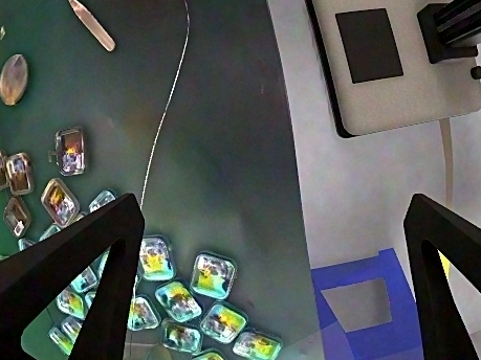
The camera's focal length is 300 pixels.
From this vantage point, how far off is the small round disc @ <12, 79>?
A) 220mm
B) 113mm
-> A)
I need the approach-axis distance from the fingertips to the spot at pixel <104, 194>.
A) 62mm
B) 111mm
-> B)
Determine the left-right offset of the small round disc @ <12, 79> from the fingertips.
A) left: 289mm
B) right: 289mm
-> A)
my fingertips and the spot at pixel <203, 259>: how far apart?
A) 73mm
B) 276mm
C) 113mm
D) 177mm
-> D)
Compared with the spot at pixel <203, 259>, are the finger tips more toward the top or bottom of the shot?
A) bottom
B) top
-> B)
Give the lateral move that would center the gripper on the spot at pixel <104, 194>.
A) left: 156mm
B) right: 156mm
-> A)
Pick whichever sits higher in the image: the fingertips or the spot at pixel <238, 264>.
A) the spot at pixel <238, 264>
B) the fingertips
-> B)
